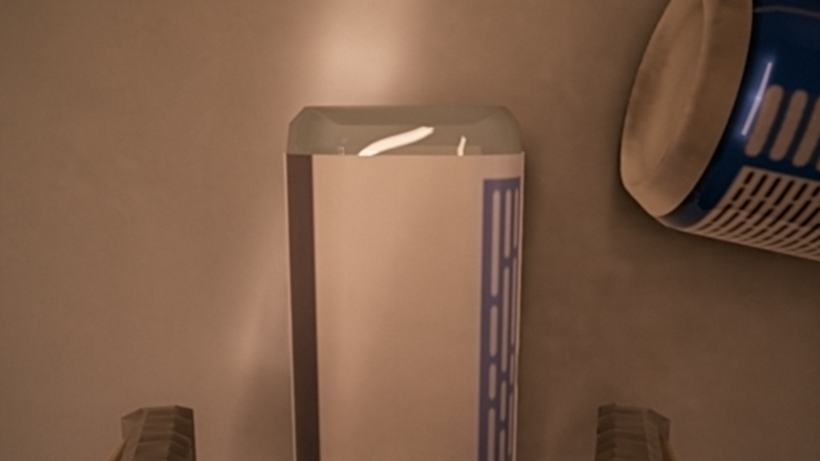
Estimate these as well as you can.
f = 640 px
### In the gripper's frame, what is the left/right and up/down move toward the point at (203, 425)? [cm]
6.8 to the left; 2.1 down

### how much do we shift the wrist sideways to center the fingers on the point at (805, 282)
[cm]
12.6 to the right

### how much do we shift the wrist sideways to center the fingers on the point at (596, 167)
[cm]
6.1 to the right

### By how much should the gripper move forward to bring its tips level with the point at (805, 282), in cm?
3.1

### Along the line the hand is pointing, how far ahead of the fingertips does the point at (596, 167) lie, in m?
0.036

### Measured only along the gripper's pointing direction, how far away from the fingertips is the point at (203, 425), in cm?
4.6

